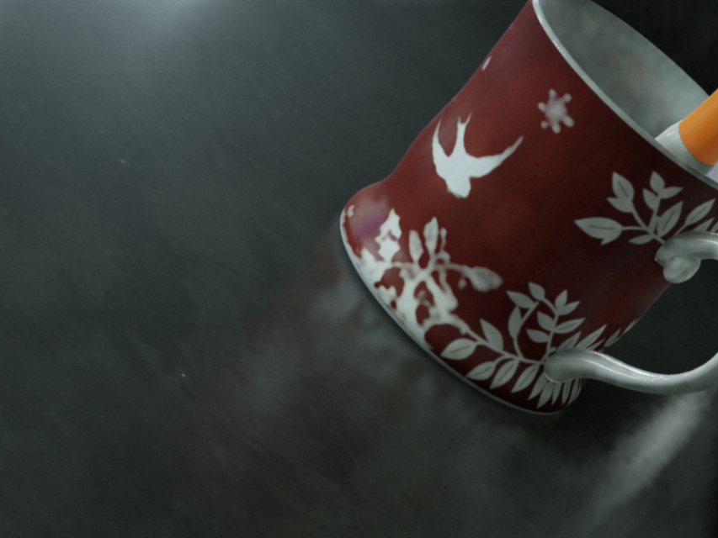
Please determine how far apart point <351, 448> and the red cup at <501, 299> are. 0.090 meters.
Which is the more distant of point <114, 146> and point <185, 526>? Point <114, 146>.
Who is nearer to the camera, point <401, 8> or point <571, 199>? Point <571, 199>.
